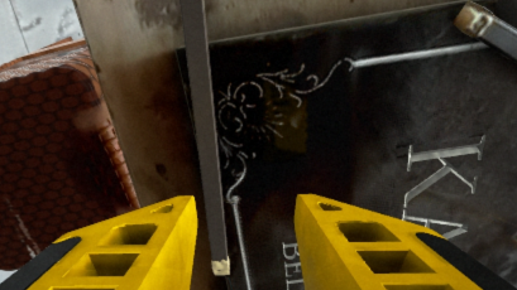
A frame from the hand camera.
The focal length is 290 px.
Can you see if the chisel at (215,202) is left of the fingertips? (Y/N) Y
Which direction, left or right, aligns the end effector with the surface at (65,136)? left
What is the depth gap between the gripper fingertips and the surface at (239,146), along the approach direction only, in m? 0.035 metres
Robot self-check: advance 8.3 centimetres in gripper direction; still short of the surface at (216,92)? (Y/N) N
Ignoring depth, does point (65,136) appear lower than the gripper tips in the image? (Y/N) N
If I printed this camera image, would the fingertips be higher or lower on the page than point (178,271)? higher
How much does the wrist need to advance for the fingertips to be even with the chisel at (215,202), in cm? 2.6 centimetres
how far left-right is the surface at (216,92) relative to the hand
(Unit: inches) left by 0.4 inches
